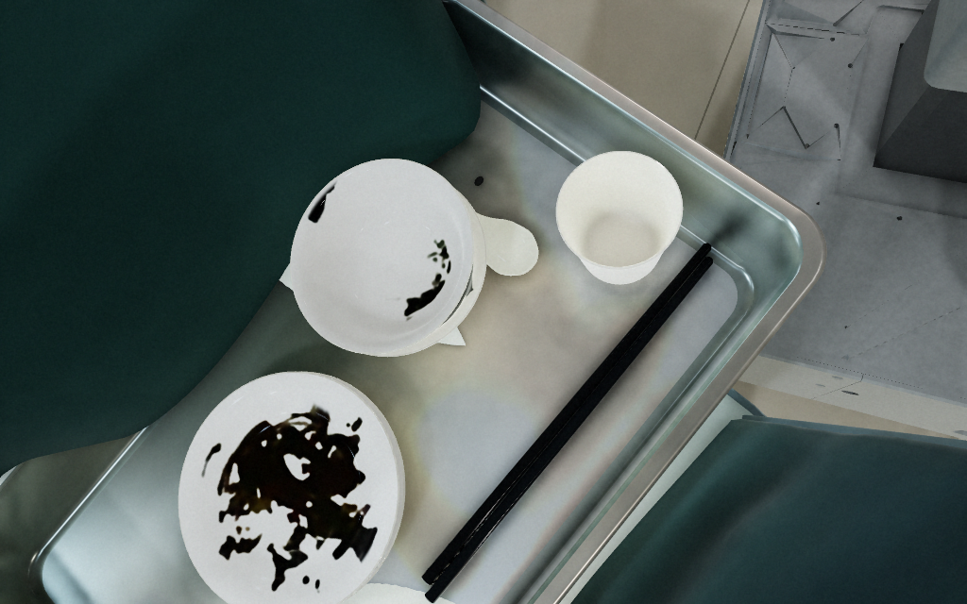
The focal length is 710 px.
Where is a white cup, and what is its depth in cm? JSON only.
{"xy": [615, 219], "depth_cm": 45.0}
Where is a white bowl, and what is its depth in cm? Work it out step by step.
Position in the image: (362, 291)
Edge pixels: (337, 346), (426, 167)
Apparent span = sqrt((426 - 337)^2 + (346 - 167)^2) = 200 px
Actual span ≈ 11.7 cm
Depth = focal length * actual span / apparent span = 710 * 11.7 / 200 = 41.5 cm
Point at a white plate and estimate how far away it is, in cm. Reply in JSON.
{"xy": [304, 468], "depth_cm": 43.9}
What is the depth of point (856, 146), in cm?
63.1
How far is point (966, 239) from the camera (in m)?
0.592
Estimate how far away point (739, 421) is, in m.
0.405
